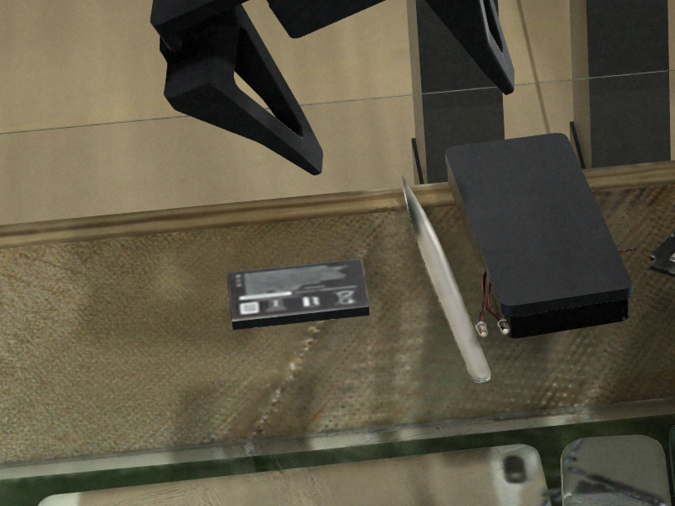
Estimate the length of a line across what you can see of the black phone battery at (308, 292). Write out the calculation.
Real size: about 5.3 cm
Edge pixels: (228, 301), (366, 286)
Apparent size = sqrt((366 - 228)^2 + (301 - 286)^2) = 139 px
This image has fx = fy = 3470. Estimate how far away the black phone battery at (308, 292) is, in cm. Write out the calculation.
Depth = focal length * real size / apparent size = 3470 * 5.3 / 139 = 132.3 cm
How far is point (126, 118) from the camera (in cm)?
320.8
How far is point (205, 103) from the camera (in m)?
1.253
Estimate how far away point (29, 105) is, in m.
3.241
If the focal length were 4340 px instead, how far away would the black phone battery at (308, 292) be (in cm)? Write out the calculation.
Depth = focal length * real size / apparent size = 4340 * 5.3 / 139 = 165.5 cm
